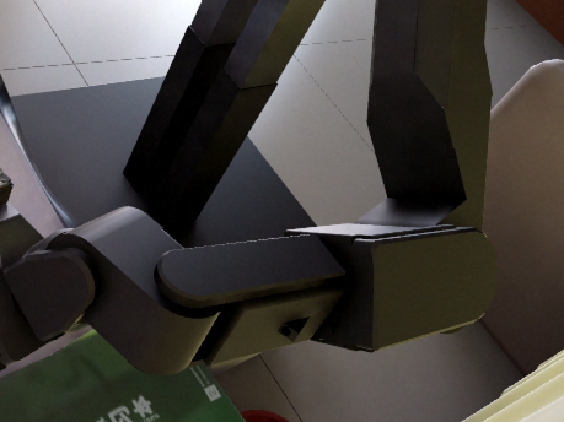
I'd like the distance from the camera to the spot at (113, 139). [cm] Just the number. 131.0
I'd like the distance from the camera to the spot at (130, 146). [cm] Just the number. 131.9
I'd like the distance from the camera to the spot at (238, 191). [cm] Just the number. 137.9
